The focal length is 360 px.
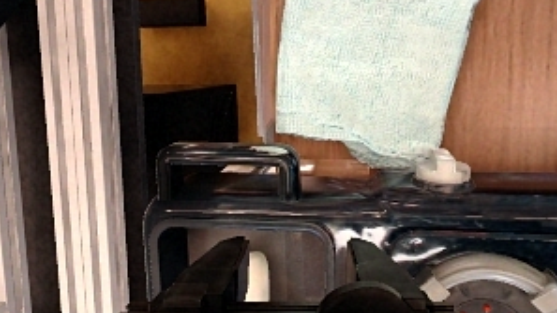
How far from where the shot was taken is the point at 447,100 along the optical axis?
193 millimetres

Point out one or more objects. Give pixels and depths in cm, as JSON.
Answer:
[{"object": "light teal cloth", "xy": [392, 102], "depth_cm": 19.9}]

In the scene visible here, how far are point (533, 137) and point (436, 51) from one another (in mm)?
76

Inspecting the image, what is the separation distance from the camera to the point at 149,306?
0.12 m

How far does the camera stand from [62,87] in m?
0.25

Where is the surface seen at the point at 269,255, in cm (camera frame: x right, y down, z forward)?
(-0.3, 5.7, 23.2)

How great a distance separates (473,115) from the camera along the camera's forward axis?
199 millimetres

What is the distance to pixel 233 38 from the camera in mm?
737

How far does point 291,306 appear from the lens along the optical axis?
0.12 meters

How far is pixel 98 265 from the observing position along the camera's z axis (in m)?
0.28

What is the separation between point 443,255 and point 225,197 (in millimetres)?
113

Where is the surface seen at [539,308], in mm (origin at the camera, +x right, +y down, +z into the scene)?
(118, 65, 162)

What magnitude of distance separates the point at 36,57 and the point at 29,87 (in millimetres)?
25

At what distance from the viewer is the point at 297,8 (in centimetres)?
19.8
